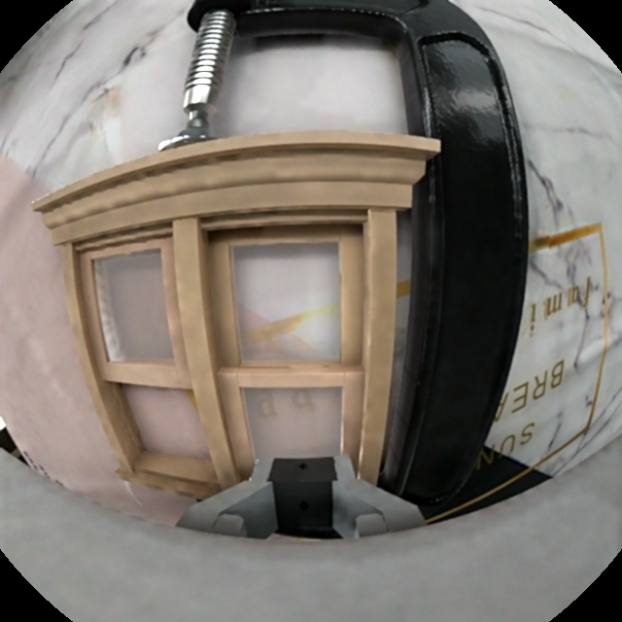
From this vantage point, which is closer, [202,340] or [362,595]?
[362,595]

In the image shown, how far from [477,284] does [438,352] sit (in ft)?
0.094

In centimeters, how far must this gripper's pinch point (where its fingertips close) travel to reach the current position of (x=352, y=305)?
6.1

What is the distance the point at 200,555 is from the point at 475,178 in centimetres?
12.2

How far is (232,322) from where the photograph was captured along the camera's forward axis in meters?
0.095

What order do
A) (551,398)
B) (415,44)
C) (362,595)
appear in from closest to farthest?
(362,595), (415,44), (551,398)

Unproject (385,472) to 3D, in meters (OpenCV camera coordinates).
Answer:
(0.038, 0.082, 0.117)

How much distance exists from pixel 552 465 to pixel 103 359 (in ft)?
1.042

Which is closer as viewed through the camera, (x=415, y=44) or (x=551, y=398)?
(x=415, y=44)

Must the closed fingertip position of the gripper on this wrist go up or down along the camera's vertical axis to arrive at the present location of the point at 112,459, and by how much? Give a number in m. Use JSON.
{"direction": "down", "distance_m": 0.043}

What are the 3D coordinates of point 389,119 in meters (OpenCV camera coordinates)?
(0.031, -0.076, 0.085)

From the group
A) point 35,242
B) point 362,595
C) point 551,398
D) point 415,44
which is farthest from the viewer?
point 551,398

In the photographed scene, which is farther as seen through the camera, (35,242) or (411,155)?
(35,242)

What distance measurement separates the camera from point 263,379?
95 millimetres

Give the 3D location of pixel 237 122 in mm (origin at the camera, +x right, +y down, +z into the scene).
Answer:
(-29, -74, 85)

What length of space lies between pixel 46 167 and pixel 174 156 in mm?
116

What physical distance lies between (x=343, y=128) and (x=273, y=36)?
6.1cm

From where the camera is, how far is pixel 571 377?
0.114 m

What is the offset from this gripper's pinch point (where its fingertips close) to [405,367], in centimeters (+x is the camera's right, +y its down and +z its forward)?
(4.0, -3.2, 2.1)

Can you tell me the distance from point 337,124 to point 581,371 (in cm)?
20.8

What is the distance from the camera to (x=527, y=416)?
0.390ft

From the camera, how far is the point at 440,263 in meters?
0.079

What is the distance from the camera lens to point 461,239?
0.081m

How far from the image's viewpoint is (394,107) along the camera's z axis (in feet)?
0.275

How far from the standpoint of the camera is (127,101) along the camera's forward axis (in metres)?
0.079

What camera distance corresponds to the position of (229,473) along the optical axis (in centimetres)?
10.0

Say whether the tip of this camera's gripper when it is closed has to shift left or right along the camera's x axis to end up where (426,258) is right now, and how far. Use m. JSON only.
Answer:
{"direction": "right", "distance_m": 0.040}
